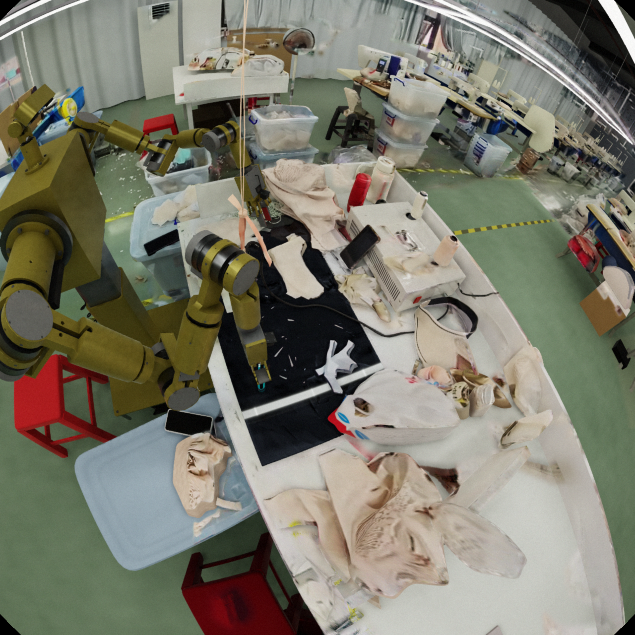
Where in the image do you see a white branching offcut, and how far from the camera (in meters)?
(344, 364), 0.801 meters

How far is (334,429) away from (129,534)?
700 millimetres

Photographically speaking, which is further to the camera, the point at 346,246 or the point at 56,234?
the point at 346,246

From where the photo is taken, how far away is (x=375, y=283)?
956mm

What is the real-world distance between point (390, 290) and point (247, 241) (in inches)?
19.86

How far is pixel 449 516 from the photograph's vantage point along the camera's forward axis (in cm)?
49.4

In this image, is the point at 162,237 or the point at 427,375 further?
the point at 162,237

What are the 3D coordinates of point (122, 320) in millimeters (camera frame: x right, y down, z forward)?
(-671, 11, 882)

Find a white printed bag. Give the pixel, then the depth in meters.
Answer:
(419, 419), 0.680 meters

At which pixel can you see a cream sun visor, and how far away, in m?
(439, 344), 0.833 m

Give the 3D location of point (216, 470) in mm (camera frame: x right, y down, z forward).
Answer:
(-276, 417, 711)

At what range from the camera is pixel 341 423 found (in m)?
0.686

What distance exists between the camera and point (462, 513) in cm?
49.9

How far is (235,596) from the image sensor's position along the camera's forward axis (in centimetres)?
67.2

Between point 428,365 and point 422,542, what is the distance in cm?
51.3

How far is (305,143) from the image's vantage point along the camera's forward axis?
214.6 cm

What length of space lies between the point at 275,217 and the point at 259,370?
67.3 cm

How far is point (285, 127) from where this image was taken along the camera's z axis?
1.960 meters

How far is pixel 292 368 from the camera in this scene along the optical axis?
31.31 inches

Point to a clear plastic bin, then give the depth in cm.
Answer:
[293,124], 194.8 cm

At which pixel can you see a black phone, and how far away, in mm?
(359,250), 977 mm

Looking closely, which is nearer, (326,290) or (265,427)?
(265,427)
